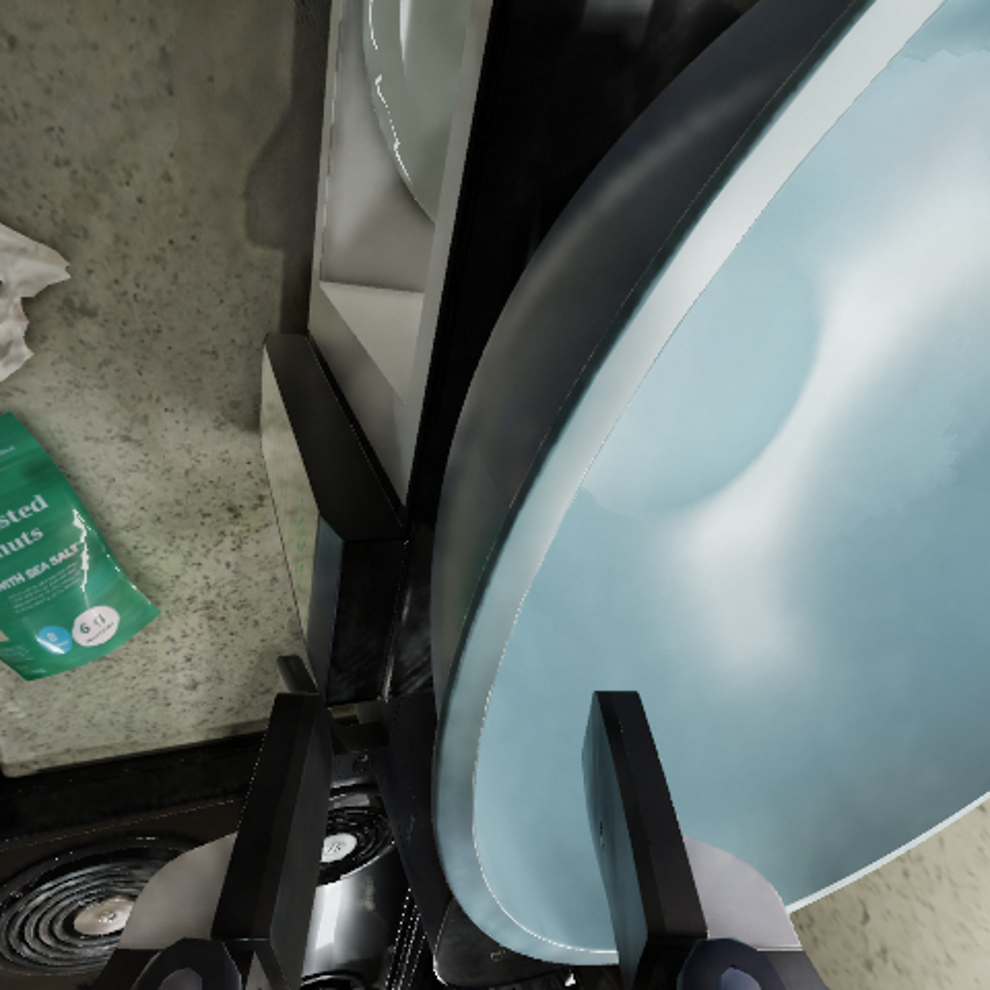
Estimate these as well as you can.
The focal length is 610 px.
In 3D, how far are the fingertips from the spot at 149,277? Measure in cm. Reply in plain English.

The separation between the fingertips and the spot at 149,277 measures 39.8 cm.

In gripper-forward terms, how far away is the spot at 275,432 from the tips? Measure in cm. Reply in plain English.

The approach depth from the fingertips to the spot at 275,432 is about 24.1 cm.

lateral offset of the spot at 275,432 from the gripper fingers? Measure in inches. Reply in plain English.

The sideways correction needed to align the end effector with the spot at 275,432 is 4.1 in left.

